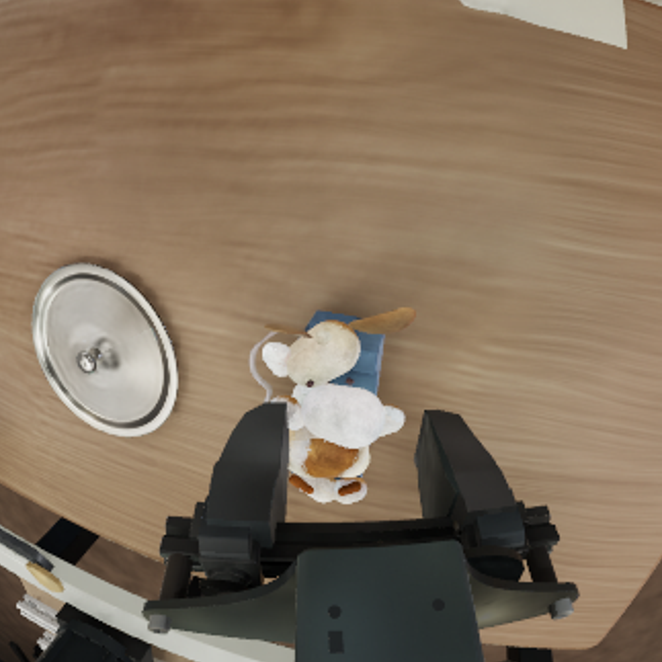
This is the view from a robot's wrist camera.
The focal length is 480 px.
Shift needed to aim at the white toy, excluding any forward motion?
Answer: 0.4cm to the left, 1.9cm down
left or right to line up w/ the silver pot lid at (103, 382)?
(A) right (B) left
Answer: (B)
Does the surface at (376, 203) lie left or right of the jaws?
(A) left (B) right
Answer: (B)
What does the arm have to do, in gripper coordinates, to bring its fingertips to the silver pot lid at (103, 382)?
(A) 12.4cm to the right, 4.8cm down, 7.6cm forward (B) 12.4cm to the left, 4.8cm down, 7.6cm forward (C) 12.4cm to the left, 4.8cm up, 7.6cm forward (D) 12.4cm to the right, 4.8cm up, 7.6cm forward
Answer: (B)
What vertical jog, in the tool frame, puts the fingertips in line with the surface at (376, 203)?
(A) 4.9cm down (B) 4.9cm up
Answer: (B)
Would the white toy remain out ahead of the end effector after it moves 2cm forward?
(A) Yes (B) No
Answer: (B)
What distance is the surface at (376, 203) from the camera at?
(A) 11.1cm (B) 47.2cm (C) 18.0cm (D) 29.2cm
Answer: (C)
